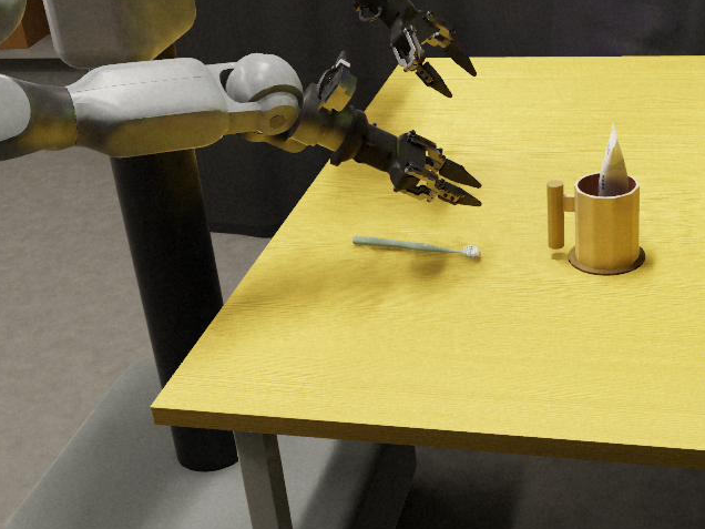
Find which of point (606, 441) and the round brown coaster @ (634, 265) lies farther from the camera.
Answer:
round brown coaster @ (634, 265)
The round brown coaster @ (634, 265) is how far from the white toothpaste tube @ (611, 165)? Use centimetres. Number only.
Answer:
14
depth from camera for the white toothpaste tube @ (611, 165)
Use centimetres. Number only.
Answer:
148
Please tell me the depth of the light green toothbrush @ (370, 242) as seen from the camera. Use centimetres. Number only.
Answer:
165
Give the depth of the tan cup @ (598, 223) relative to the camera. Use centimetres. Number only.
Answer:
149
